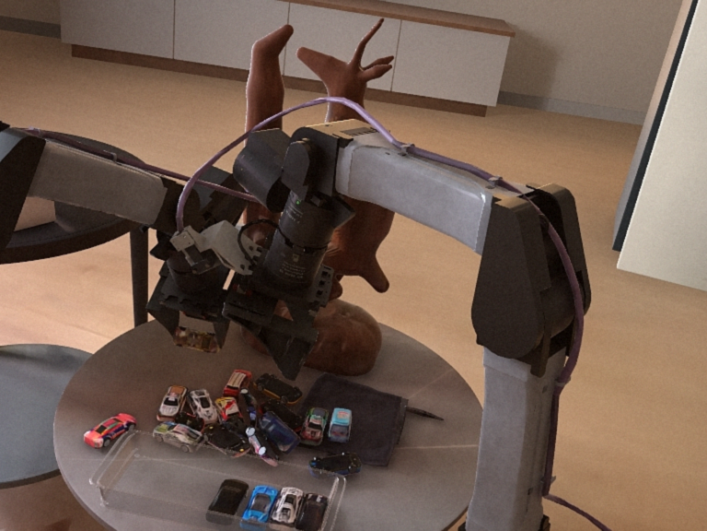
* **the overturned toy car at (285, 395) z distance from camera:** 1082 mm.
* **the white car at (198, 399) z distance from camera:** 1046 mm.
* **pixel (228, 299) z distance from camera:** 787 mm.
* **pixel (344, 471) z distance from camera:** 956 mm.
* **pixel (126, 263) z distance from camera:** 2231 mm.
